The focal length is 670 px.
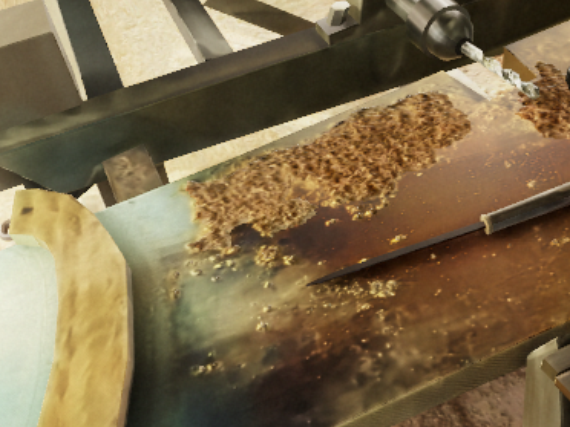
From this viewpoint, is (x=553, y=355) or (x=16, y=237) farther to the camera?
(x=16, y=237)

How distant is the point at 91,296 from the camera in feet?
1.742

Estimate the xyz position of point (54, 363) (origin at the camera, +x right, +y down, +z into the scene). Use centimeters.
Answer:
(-17.2, 11.2, 49.0)

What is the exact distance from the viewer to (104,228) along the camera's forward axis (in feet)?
1.916

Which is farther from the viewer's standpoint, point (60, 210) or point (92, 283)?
point (60, 210)

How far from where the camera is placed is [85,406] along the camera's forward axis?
45.9cm

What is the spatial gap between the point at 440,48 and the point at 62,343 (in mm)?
456

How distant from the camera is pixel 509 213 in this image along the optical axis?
0.510 metres

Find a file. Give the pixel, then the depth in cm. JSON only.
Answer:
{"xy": [555, 195], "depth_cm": 51.1}

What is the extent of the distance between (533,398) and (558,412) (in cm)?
2.7

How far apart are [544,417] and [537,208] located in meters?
0.154

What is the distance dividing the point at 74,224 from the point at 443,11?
1.360 feet

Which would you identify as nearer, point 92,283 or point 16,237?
point 92,283

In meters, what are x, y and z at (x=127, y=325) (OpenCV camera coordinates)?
(-0.121, 0.086, 0.505)

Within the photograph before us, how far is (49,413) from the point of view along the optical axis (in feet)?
1.508

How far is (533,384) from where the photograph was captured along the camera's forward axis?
1.512 feet

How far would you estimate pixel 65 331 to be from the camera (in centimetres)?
51.0

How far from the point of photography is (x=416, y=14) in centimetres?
69.7
